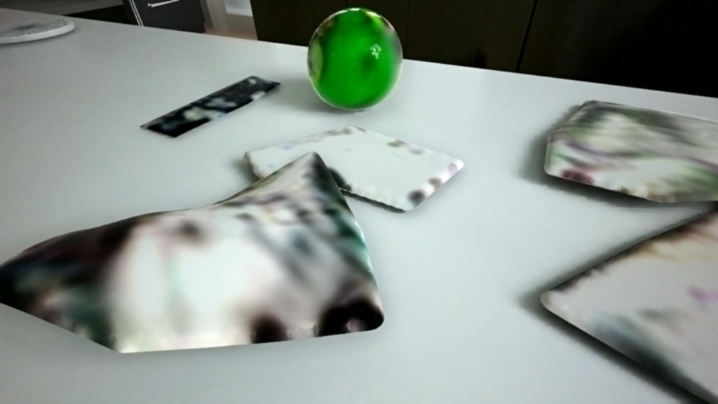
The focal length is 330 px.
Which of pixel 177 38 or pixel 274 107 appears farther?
pixel 177 38

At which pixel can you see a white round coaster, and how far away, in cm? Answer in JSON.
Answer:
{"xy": [54, 29], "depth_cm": 41.8}

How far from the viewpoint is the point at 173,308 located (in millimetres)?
77

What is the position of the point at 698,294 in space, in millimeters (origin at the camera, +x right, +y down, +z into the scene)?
(111, 30, 108)

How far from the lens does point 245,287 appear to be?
8.8 cm

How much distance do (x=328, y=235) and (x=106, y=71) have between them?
13.18 inches

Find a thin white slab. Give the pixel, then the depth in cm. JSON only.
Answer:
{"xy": [354, 168], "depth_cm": 16.7}

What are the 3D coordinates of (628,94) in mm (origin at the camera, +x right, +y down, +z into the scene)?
(203, -81, 248)

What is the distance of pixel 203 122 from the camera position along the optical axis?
0.22 m

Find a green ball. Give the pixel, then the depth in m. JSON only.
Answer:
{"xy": [369, 49], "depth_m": 0.196}

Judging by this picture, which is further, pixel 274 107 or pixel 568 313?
pixel 274 107

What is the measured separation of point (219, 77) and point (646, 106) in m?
0.34

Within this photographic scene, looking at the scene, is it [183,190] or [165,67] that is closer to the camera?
[183,190]

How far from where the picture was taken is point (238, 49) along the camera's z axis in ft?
1.19

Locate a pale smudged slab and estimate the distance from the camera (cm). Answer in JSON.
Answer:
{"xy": [616, 138], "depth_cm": 17.6}

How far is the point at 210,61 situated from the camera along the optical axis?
33.2 centimetres

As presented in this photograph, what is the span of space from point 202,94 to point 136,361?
0.724ft

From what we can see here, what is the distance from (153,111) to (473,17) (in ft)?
6.30

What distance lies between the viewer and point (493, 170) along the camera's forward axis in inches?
6.93

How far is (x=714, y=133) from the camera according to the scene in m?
0.18

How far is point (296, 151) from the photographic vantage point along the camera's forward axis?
176 millimetres
